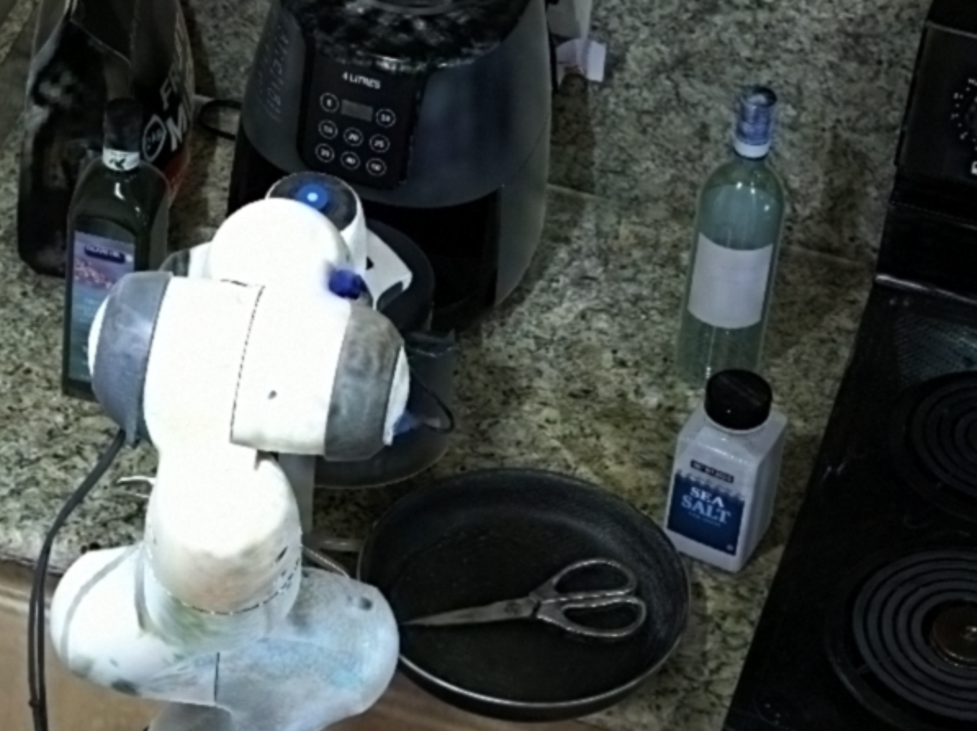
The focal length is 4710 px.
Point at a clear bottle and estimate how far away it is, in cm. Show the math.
Position in the image: (729, 247)
Endpoints: (690, 244), (777, 258)
Size in pixels = sqrt((777 - 690)^2 + (258 - 244)^2) = 88 px
Actual size: about 7.4 cm
Depth = focal length * actual size / size in pixels = 4710 * 7.4 / 88 = 396.1 cm
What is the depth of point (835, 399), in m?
4.024
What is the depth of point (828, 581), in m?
3.870
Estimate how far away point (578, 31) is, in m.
4.187
